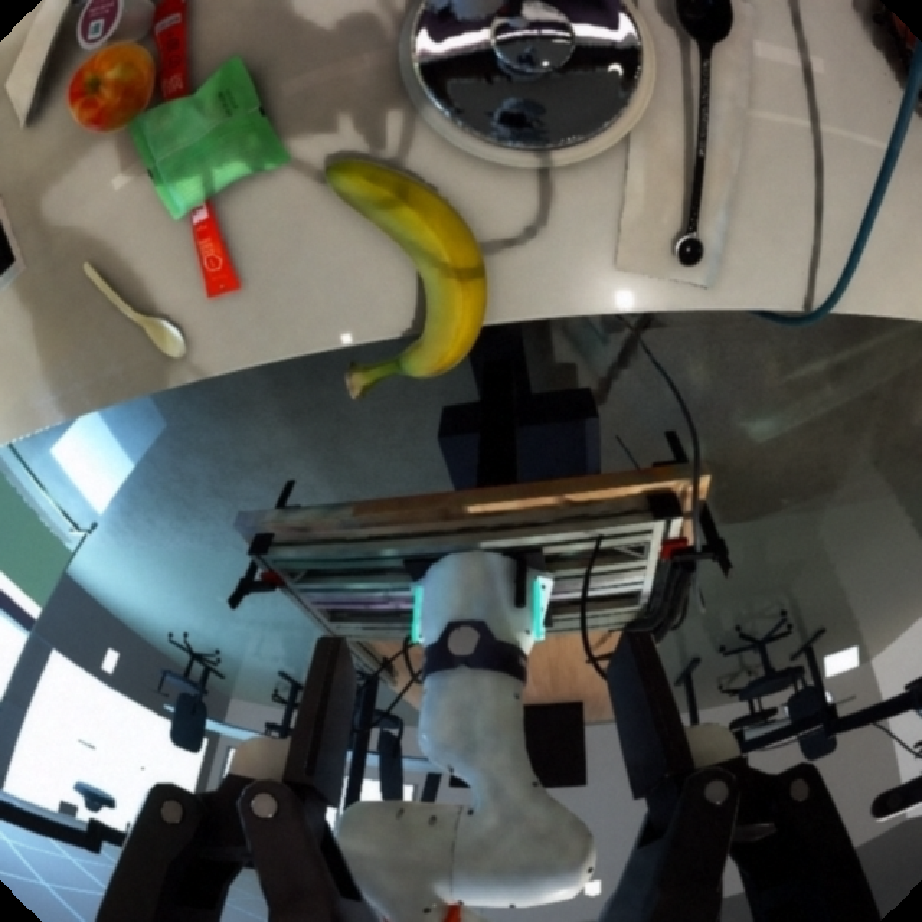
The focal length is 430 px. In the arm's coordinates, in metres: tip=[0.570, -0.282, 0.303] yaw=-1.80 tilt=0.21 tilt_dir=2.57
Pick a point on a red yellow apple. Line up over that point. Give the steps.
Red yellow apple: at (140, 97)
Where the gripper would land: (494, 285)
Offset right in the image ≈ -0.237 m
Offset up in the image ≈ 0.179 m
Image right, in the arm's axes = (cos(yaw), sin(yaw)) = (cos(-1.80), sin(-1.80)) = (-0.227, -0.974)
Image up, in the arm's axes = (-sin(yaw), cos(yaw)) = (0.974, -0.227)
Move = offset right * image right + offset up * image up = -0.237 * (-0.227, -0.974) + 0.179 * (0.974, -0.227) = (0.228, 0.190) m
Goal = tip + move = (0.570, -0.282) + (0.228, 0.190) = (0.798, -0.092) m
Length of the move = sqrt(0.228^2 + 0.190^2) = 0.297 m
Lined up before the move (within 0.02 m)? 0.297 >= 0.02, so no
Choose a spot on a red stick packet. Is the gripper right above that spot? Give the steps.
Red stick packet: at (170, 82)
Where the gripper would land: (494, 285)
Offset right in the image ≈ -0.226 m
Offset up in the image ≈ 0.186 m
Image right, in the arm's axes = (cos(yaw), sin(yaw)) = (cos(-1.80), sin(-1.80)) = (-0.227, -0.974)
Image up, in the arm's axes = (-sin(yaw), cos(yaw)) = (0.974, -0.227)
Move = offset right * image right + offset up * image up = -0.226 * (-0.227, -0.974) + 0.186 * (0.974, -0.227) = (0.232, 0.178) m
Goal = tip + move = (0.570, -0.282) + (0.232, 0.178) = (0.802, -0.104) m
Length of the move = sqrt(0.232^2 + 0.178^2) = 0.292 m
Lined up (within 0.02 m)? 0.292 >= 0.02, so no
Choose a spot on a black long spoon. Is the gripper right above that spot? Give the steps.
Black long spoon: at (686, 245)
Where the gripper would land: (494, 285)
Offset right in the image ≈ 0.135 m
Offset up in the image ≈ 0.048 m
Image right, in the arm's axes = (cos(yaw), sin(yaw)) = (cos(-1.80), sin(-1.80)) = (-0.227, -0.974)
Image up, in the arm's axes = (-sin(yaw), cos(yaw)) = (0.974, -0.227)
Move = offset right * image right + offset up * image up = 0.135 * (-0.227, -0.974) + 0.048 * (0.974, -0.227) = (0.016, -0.142) m
Goal = tip + move = (0.570, -0.282) + (0.016, -0.142) = (0.586, -0.424) m
Length of the move = sqrt(0.016^2 + (-0.142)^2) = 0.143 m
Lined up (within 0.02 m)? 0.143 >= 0.02, so no
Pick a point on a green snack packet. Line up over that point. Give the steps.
Green snack packet: at (211, 128)
Where the gripper would land: (494, 285)
Offset right in the image ≈ -0.183 m
Offset up in the image ≈ 0.136 m
Image right, in the arm's axes = (cos(yaw), sin(yaw)) = (cos(-1.80), sin(-1.80)) = (-0.227, -0.974)
Image up, in the arm's axes = (-sin(yaw), cos(yaw)) = (0.974, -0.227)
Move = offset right * image right + offset up * image up = -0.183 * (-0.227, -0.974) + 0.136 * (0.974, -0.227) = (0.174, 0.147) m
Goal = tip + move = (0.570, -0.282) + (0.174, 0.147) = (0.744, -0.135) m
Length of the move = sqrt(0.174^2 + 0.147^2) = 0.228 m
Lined up before the move (within 0.02 m)? 0.228 >= 0.02, so no
